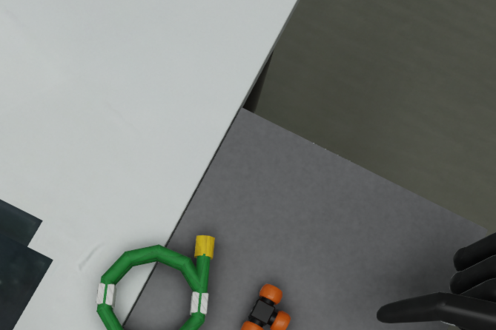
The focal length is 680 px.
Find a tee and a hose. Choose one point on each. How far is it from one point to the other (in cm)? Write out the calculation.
Tee: at (265, 305), depth ~ 54.4 cm
Hose: at (138, 257), depth ~ 53.9 cm
Gap in the image plane ~ 10.8 cm
Depth gap = 54.4 - 53.9 = 0.5 cm
Straight-line distance = sqrt(gap in the image plane**2 + depth gap**2) = sqrt(10.8**2 + 0.5**2) = 10.8 cm
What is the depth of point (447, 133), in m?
1.433
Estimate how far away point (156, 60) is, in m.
0.602
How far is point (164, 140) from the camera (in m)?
0.586
